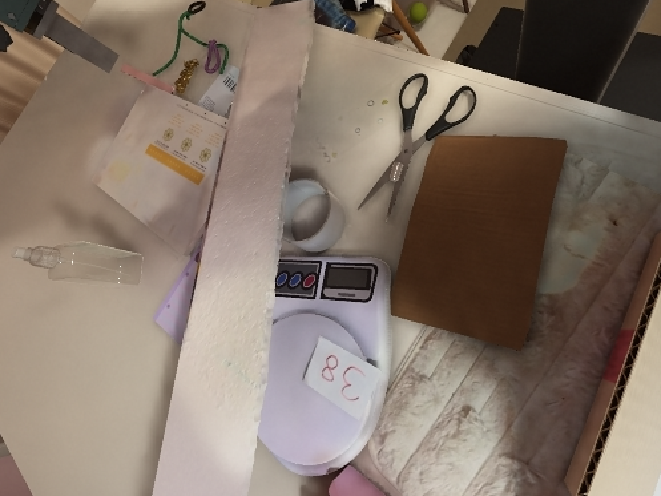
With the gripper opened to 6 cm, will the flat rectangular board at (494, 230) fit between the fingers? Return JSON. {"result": false}
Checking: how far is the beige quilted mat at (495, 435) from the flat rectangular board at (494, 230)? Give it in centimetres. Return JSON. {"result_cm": 19.4}
